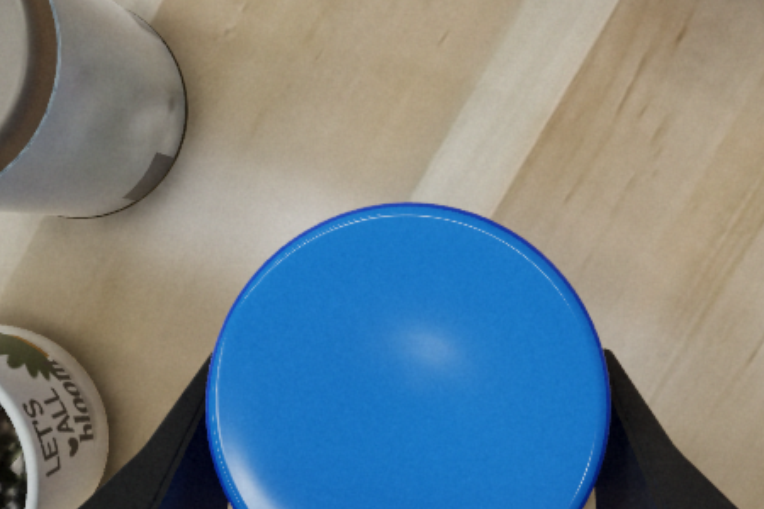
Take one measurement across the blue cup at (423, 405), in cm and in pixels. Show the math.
Actual span ≈ 6.2 cm
Edge pixels: (205, 405), (611, 405)
Apparent span = 611 − 205 = 406 px
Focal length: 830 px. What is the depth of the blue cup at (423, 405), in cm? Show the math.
Depth = focal length × actual span / apparent span = 830 × 6.2 / 406 = 12.7 cm
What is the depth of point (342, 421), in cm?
12.7
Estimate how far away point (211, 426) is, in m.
0.126
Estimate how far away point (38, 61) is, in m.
0.185
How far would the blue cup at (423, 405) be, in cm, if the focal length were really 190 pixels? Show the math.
Depth = focal length × actual span / apparent span = 190 × 6.2 / 406 = 2.9 cm
